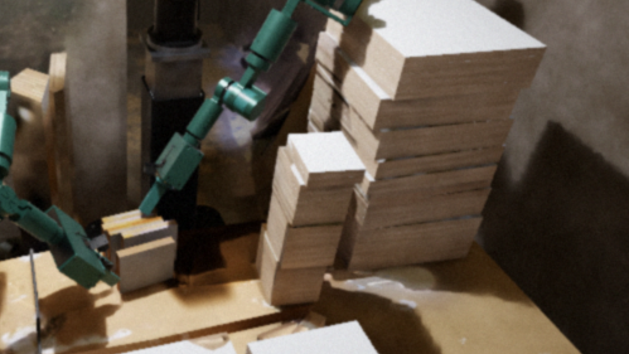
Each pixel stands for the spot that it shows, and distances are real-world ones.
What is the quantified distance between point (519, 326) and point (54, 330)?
970 millimetres

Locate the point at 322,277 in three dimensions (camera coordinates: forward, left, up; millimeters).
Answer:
(1296, -10, -204)

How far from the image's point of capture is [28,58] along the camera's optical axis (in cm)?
196.3

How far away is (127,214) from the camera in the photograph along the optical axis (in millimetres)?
1291

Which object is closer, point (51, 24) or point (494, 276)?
point (494, 276)

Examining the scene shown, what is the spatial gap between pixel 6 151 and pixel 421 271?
0.961 meters

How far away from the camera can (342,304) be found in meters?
1.395

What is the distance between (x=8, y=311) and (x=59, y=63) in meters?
1.011

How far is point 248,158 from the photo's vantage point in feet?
10.210

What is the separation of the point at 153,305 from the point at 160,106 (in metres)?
0.527

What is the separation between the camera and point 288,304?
4.310 ft

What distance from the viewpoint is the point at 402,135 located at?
1.294 metres

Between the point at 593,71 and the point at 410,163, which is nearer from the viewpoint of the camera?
the point at 410,163

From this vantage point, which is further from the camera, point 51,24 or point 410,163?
point 51,24

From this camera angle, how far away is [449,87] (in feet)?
4.162

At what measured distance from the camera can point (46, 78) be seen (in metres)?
1.906

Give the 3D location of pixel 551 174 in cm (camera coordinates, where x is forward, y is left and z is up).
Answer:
(196.7, -65.6, 0.5)
